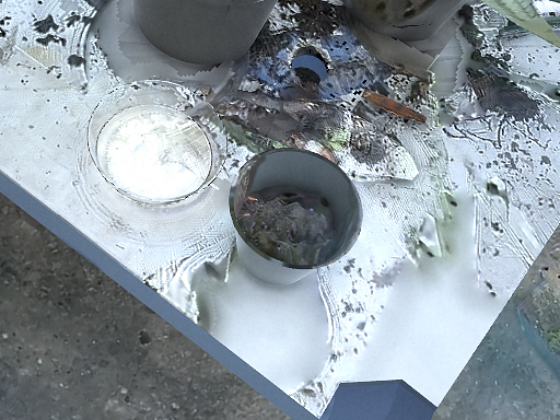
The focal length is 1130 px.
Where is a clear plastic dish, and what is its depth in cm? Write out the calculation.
Location: (179, 148)
Endpoints: (108, 93), (204, 189)
Apparent size = √((204 - 108)² + (189 - 93)²) = 136 px
Real size ≈ 14.1 cm
Depth = focal length · real size / apparent size = 1130 · 14.1 / 136 = 117.2 cm
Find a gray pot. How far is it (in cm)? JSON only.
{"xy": [293, 199], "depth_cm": 112.6}
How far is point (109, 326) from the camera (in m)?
1.700
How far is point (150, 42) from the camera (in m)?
1.235
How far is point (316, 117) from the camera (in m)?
1.225
